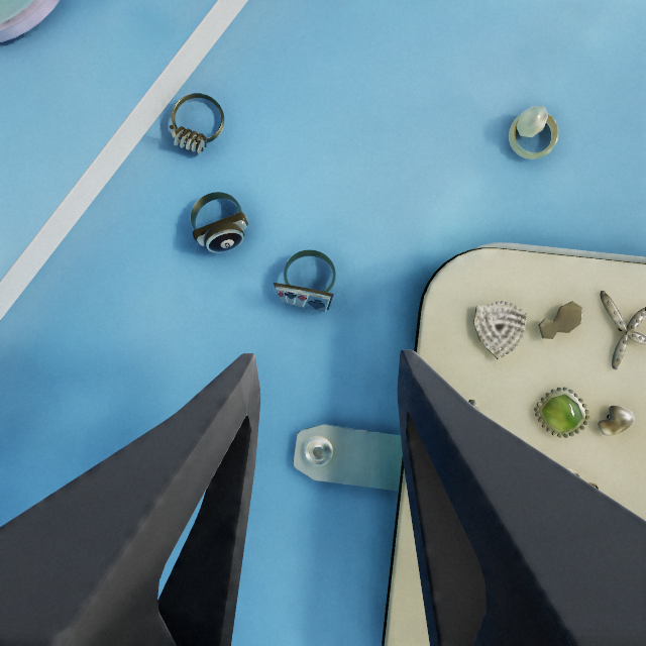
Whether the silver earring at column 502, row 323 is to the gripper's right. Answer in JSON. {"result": true}
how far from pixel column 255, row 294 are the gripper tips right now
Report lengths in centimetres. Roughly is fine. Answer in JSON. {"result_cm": 8}
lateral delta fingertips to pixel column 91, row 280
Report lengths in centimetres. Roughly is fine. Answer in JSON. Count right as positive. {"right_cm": -9}
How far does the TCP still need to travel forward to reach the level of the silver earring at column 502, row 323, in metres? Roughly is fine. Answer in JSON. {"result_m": 0.04}
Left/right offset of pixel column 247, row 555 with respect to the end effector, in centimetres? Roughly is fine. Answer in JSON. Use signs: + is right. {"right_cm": -3}
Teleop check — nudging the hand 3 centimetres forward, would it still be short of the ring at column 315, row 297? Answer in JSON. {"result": true}
